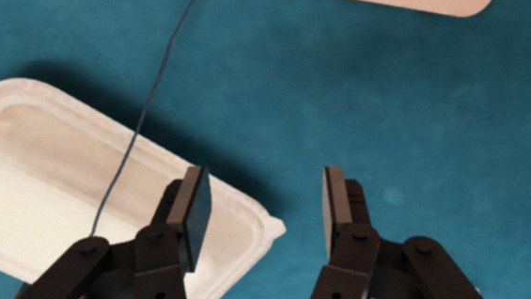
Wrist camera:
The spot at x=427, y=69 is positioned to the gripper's right.
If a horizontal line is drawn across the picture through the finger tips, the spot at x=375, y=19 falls above it.
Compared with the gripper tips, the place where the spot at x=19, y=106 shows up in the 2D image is higher.
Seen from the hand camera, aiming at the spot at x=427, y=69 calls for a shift up.
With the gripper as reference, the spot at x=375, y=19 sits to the right.
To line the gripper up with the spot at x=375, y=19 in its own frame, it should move 0.054 m right and 0.040 m up.
